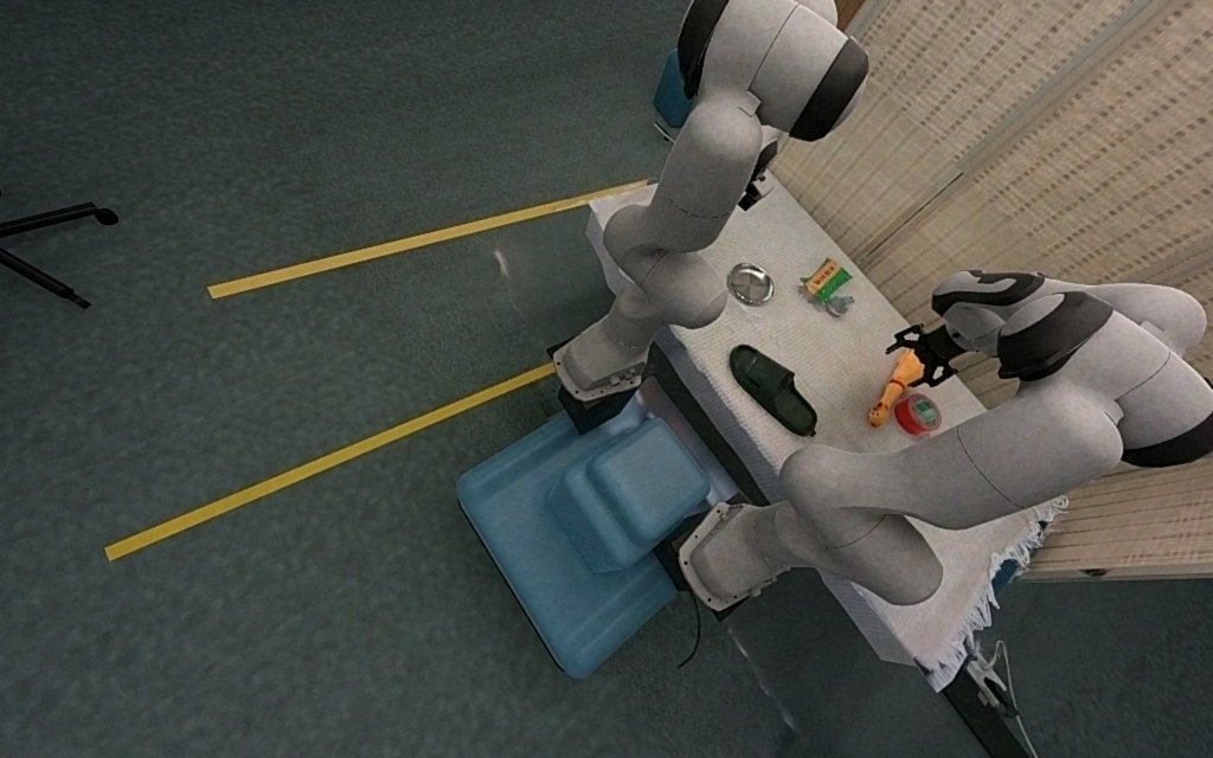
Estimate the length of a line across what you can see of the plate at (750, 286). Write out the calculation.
Real size: about 13.9 cm
Edges: (734, 265), (769, 300)
Size in the image = sqrt((769 - 734)^2 + (300 - 265)^2) = 49 px
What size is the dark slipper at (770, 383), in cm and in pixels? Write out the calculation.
Real size: about 27.5 cm
Edges: (733, 348), (816, 426)
Size in the image = sqrt((816 - 733)^2 + (426 - 348)^2) = 114 px
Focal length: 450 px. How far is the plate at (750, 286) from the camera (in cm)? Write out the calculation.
Depth = focal length * real size / size in the image = 450 * 13.9 / 49 = 127.7 cm
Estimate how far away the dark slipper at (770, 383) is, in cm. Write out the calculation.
Depth = focal length * real size / size in the image = 450 * 27.5 / 114 = 108.6 cm
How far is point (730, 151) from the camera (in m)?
0.501
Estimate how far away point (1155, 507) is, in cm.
115.4
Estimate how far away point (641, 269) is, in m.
0.745
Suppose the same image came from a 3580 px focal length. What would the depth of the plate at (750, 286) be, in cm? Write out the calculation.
Depth = focal length * real size / size in the image = 3580 * 13.9 / 49 = 1015.6 cm
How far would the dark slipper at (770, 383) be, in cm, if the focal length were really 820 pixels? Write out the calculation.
Depth = focal length * real size / size in the image = 820 * 27.5 / 114 = 197.8 cm
